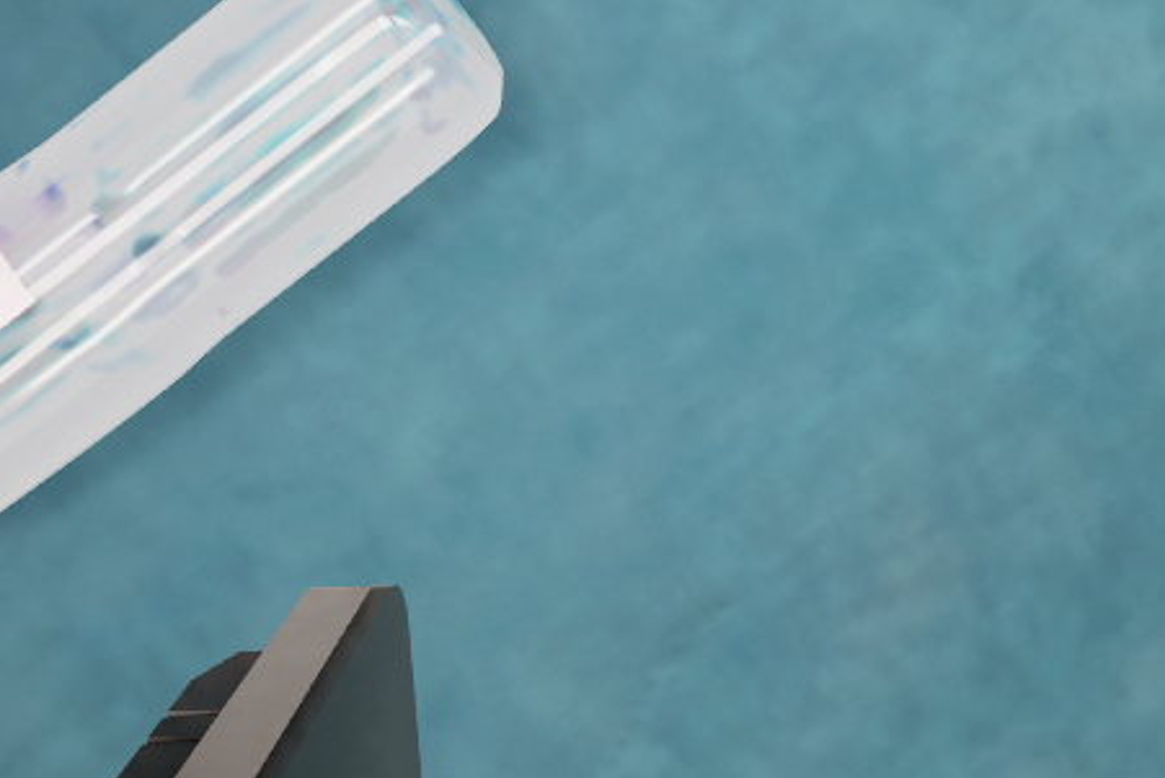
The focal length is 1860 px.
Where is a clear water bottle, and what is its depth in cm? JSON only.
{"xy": [311, 63], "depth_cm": 34.9}
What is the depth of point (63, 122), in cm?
40.1
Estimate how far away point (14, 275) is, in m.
0.352
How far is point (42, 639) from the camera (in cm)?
41.9
